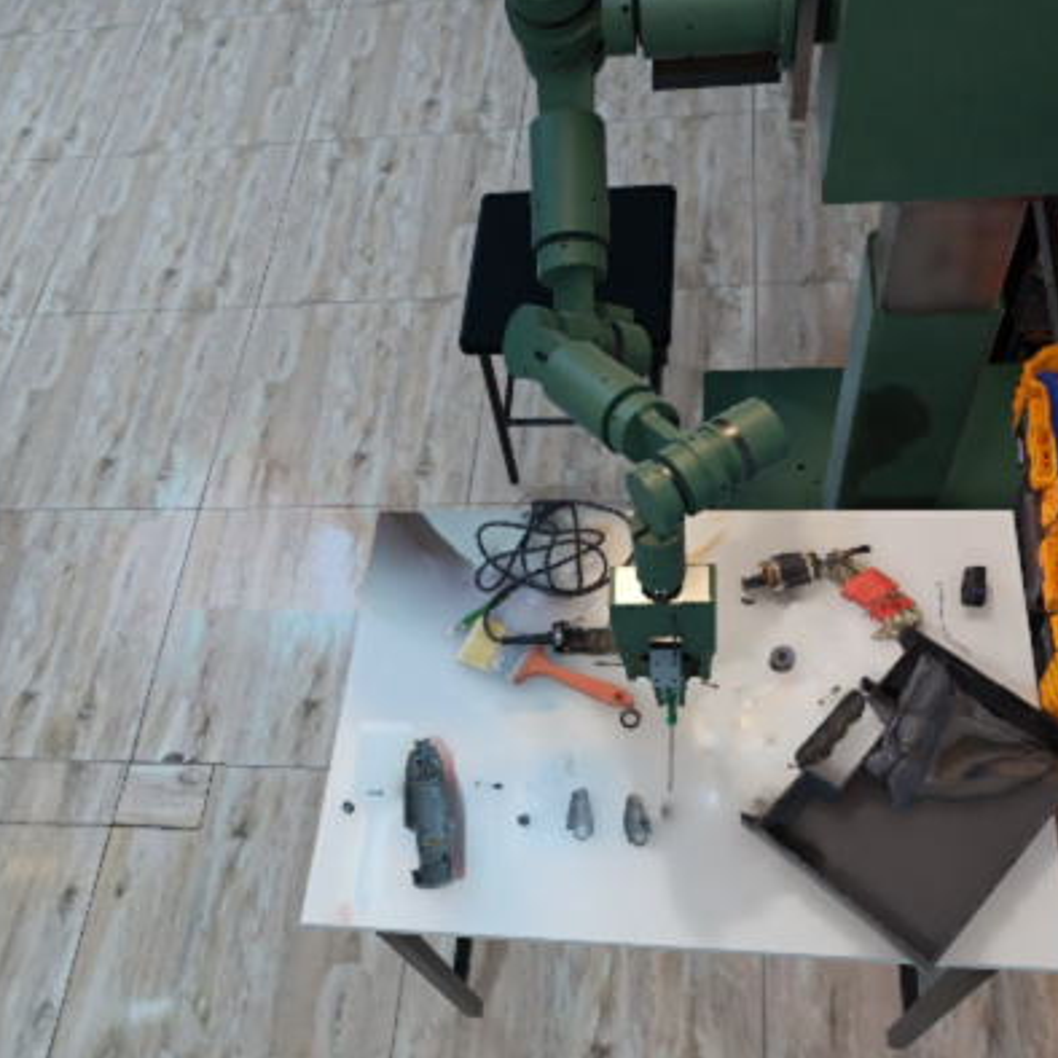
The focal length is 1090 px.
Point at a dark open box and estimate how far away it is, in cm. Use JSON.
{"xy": [935, 847], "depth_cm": 106.5}
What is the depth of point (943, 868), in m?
1.054
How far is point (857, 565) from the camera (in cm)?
122.0
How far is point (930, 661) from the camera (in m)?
1.098
